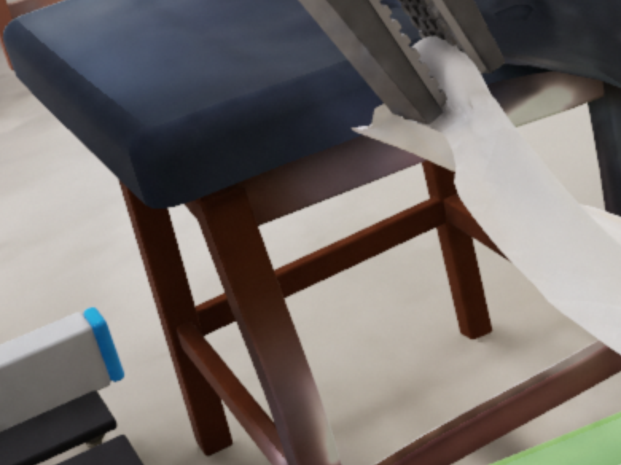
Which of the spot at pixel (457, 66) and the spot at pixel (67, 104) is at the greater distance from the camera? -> Comparing the spot at pixel (67, 104) and the spot at pixel (457, 66), the more distant object is the spot at pixel (67, 104).
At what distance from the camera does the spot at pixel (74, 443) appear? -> In this image, the depth of the spot at pixel (74, 443) is roughly 137.1 centimetres.
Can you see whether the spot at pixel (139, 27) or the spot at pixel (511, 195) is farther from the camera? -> Of the spot at pixel (139, 27) and the spot at pixel (511, 195), the camera is farther from the spot at pixel (139, 27).
